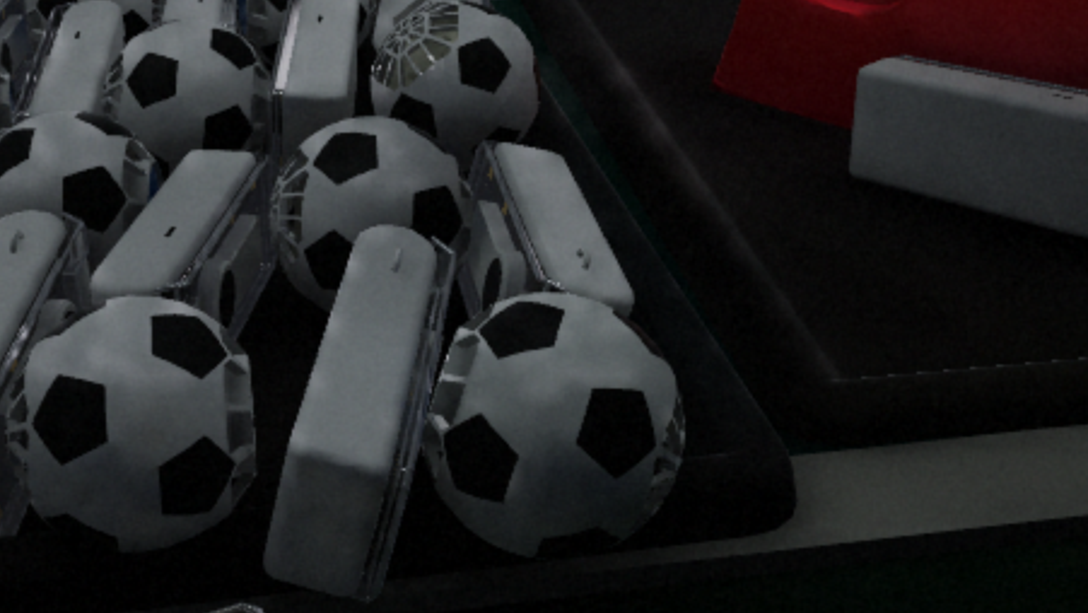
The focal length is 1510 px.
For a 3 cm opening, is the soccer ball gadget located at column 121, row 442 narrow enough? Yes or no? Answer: no
